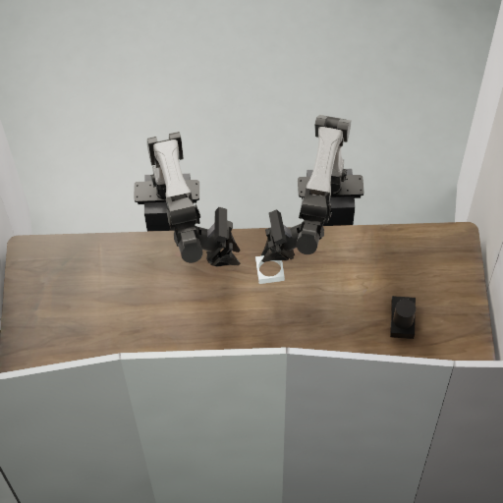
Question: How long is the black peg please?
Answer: 12 centimeters

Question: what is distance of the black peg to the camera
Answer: 350 centimeters

